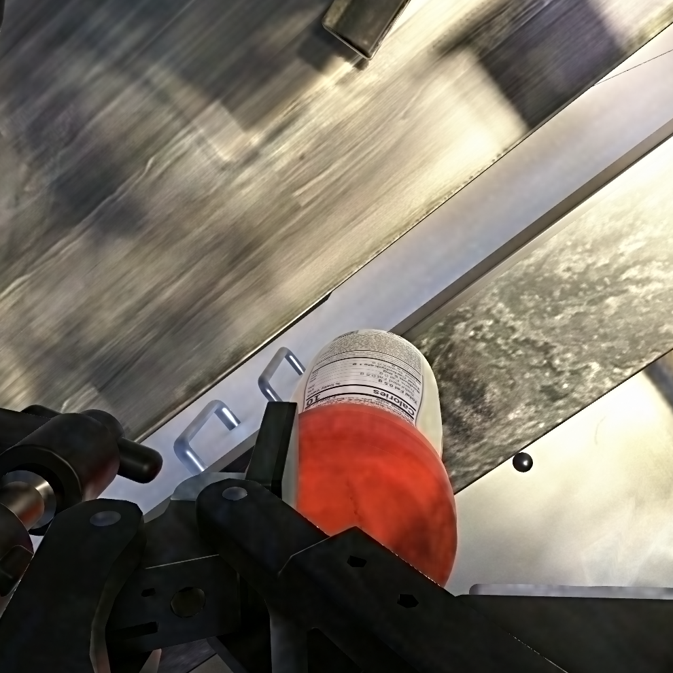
Input: Nearer to camera: the spot at (553,5), or the spot at (339,604)?
Output: the spot at (339,604)
Input: I'd like the distance from the camera to the spot at (659,554).
Output: 54.4 cm
Input: How far off is the spot at (339,604) from the spot at (553,5)?
Output: 123.3 cm
Input: Where along the depth axis is the spot at (637,54), counting from the camera?
Output: 94.9 cm
Input: What's the camera depth reading for the spot at (399,460)?
Output: 21.1 cm
